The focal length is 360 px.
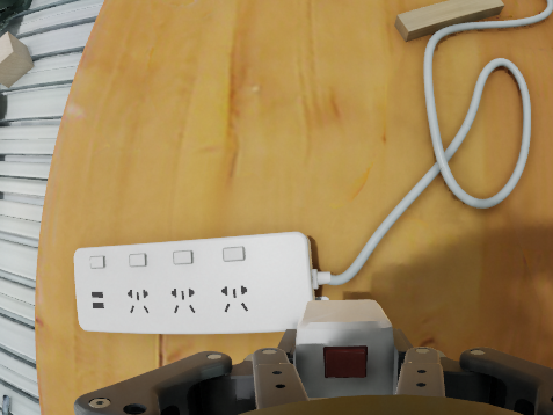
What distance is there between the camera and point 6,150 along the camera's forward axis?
365 mm

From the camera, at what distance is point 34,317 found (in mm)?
326

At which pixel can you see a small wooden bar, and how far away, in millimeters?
[480,1], 277 millimeters

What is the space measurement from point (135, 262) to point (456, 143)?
282mm

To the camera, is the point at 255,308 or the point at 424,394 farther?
the point at 255,308

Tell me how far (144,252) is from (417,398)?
27.5 cm

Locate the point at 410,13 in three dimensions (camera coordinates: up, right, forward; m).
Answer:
(0.183, 0.118, 0.285)

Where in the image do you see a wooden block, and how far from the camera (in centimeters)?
(13, 55), 34.0 centimeters

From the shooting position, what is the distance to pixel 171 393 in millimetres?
90

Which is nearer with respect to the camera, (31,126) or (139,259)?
(139,259)

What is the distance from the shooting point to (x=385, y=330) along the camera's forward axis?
0.126m

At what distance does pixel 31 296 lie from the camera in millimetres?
330

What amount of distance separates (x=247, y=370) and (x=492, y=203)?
24.4 centimetres

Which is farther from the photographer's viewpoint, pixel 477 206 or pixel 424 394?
pixel 477 206

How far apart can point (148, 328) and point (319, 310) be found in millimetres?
177

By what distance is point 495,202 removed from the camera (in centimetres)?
25.9

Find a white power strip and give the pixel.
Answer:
(124,289)

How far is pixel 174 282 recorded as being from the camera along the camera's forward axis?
0.270m

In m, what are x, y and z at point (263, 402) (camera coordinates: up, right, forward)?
(-0.042, -0.004, 0.071)

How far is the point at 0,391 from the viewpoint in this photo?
0.324 meters
